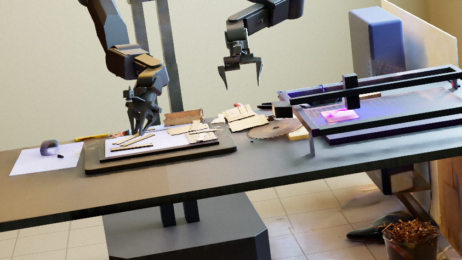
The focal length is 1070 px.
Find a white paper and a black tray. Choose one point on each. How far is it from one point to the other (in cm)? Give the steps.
White paper: pixel (70, 151), depth: about 349.3 cm
Black tray: pixel (224, 142), depth: about 325.9 cm
Gap across the image: about 49.5 cm
Depth gap = 349.3 - 325.9 = 23.4 cm
Straight-line distance = sqrt(gap across the image^2 + depth gap^2) = sqrt(49.5^2 + 23.4^2) = 54.8 cm
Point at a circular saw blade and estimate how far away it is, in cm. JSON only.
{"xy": [267, 131], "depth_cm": 335.1}
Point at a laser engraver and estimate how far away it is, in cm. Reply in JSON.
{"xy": [420, 75], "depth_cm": 353.9}
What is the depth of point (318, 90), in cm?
351.4
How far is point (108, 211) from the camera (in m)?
2.905
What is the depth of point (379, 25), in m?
4.073
